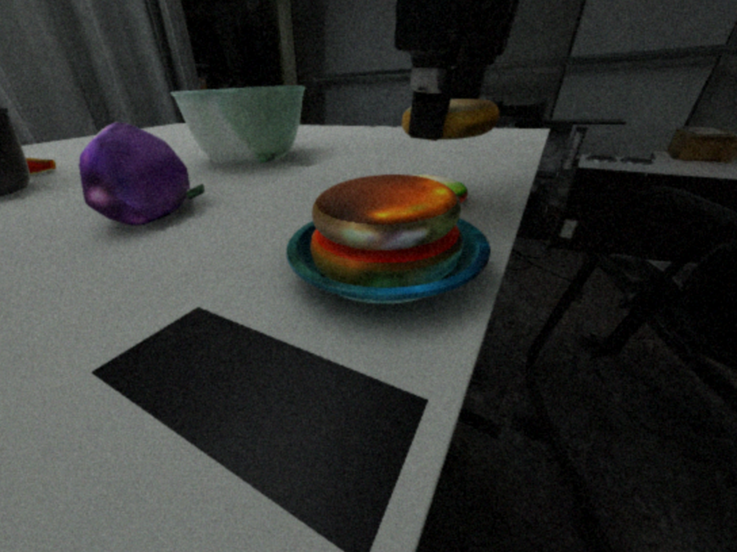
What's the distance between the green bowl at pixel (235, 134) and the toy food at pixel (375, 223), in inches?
12.2 inches
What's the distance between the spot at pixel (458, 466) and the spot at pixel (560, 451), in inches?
10.4 inches
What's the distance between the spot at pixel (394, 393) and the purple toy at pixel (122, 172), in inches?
8.8 inches
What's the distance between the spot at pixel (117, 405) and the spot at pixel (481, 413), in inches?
42.8 inches
